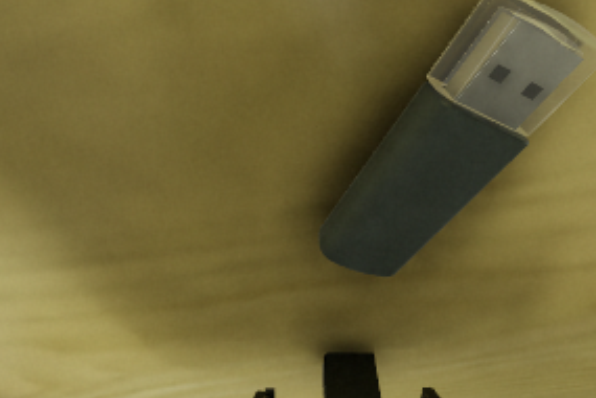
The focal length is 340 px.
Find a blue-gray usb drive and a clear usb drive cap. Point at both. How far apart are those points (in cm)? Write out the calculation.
Blue-gray usb drive: pixel (364, 237), depth ≈ 6.2 cm
Clear usb drive cap: pixel (523, 74), depth ≈ 4.5 cm
Difference in the image plane ≈ 3.1 cm
Depth difference = 6.2 − 4.5 = 1.7 cm
Distance = √(difference in the image plane² + depth difference²) = √(3.1² + 1.7²) = 3.5 cm
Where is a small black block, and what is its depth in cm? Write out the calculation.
Position in the image: (344, 382)
Edges: (322, 389), (380, 389)
Size in pixels = 380 − 322 = 58 px
True size ≈ 1.7 cm
Distance from the camera = focal length × true size ÷ size in pixels = 340 × 1.7 ÷ 58 = 10.0 cm
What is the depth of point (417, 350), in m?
0.109
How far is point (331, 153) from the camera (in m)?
0.063
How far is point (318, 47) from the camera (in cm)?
5.1
